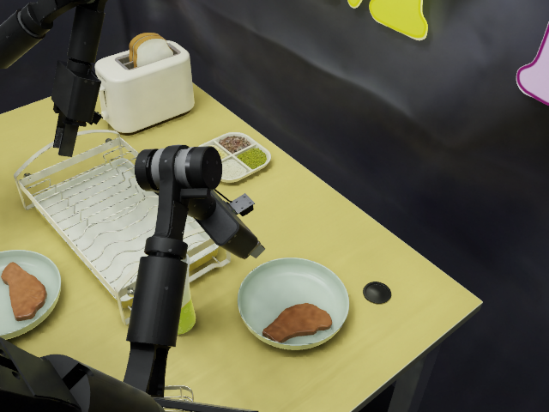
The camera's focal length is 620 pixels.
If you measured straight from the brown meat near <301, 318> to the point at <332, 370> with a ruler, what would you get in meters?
0.108
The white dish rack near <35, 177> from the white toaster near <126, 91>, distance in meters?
0.300
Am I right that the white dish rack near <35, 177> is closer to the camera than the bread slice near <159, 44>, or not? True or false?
True.
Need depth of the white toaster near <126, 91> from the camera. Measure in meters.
1.448
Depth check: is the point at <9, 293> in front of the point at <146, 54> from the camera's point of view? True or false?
True.
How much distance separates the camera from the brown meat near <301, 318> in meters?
1.113
